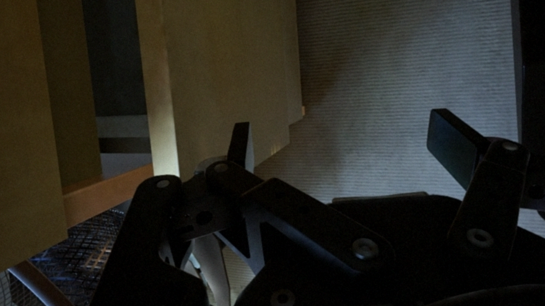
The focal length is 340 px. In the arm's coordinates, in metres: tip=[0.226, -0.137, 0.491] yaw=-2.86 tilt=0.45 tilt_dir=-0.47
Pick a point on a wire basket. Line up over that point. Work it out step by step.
Wire basket: pixel (34, 284)
Where the gripper would land: (375, 87)
Gap right in the image ≈ -0.221 m
Gap up in the image ≈ -0.108 m
Image right, in the arm's axes = (cos(yaw), sin(yaw)) = (cos(-2.86), sin(-2.86)) = (-0.961, -0.278)
Image up, in the arm's axes = (-sin(yaw), cos(yaw)) = (0.278, -0.961)
Move = gap right · image right + gap up · image up = -0.221 · (-0.961, -0.278) + (-0.108) · (0.278, -0.961) = (0.182, 0.165) m
Goal = tip + move = (0.226, -0.137) + (0.182, 0.165) = (0.408, 0.028) m
Length of the move = √(0.182² + 0.165²) = 0.246 m
Lined up before the move (within 0.02 m)? 0.246 ≥ 0.02, so no
